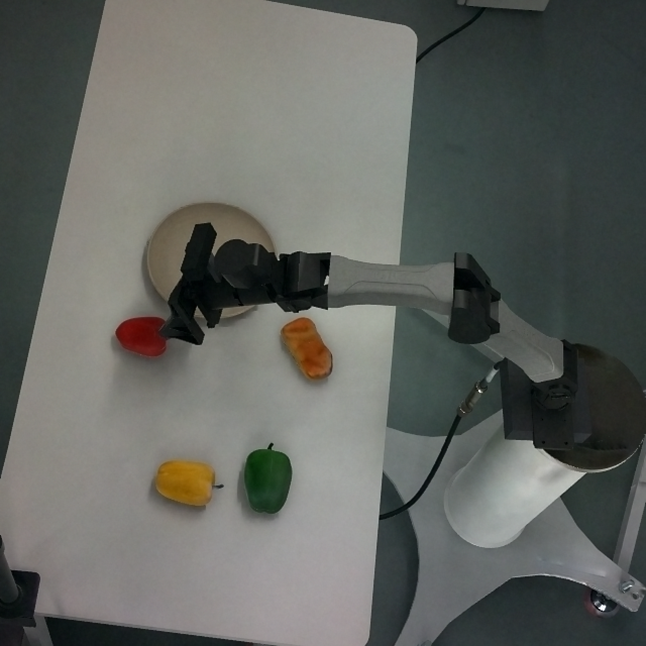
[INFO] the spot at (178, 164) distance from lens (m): 2.1
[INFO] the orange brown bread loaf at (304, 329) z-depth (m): 2.0
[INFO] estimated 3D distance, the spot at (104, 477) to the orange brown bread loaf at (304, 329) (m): 0.4
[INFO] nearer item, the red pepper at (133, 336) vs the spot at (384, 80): red pepper at (133, 336)
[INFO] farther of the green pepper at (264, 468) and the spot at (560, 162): spot at (560, 162)
